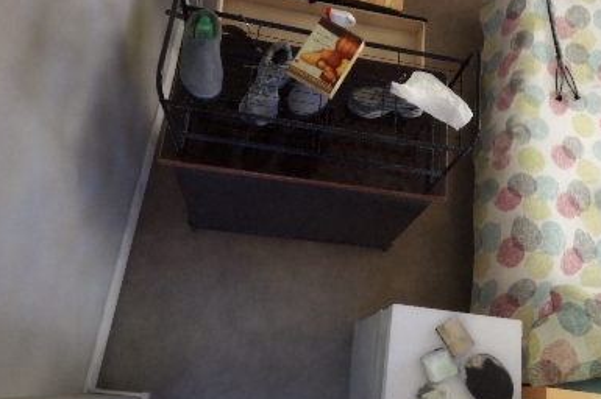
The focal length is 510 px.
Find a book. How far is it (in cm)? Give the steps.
Pixel: (312, 70)
Endpoints: (304, 44), (347, 70)
Size in the image = sqrt((347 - 304)^2 + (70 - 44)^2) = 50 px
Real size: about 13.6 cm
Depth = focal length * real size / size in the image = 510 * 13.6 / 50 = 138.7 cm
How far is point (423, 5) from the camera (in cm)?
290.1
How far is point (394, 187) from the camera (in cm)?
165.6
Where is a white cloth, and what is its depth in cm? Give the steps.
Pixel: (451, 105)
Endpoints: (407, 82), (472, 116)
Size in the image = sqrt((472 - 407)^2 + (116 - 82)^2) = 73 px
Real size: about 20.6 cm
Depth = focal length * real size / size in the image = 510 * 20.6 / 73 = 143.9 cm
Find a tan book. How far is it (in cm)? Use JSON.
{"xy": [456, 329], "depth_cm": 165.1}
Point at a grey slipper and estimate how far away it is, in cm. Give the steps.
Pixel: (200, 64)
Endpoints: (181, 56), (219, 56)
Size in the image = 219 - 181 = 38 px
Real size: about 9.4 cm
Depth = focal length * real size / size in the image = 510 * 9.4 / 38 = 126.2 cm
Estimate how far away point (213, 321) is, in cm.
217.4
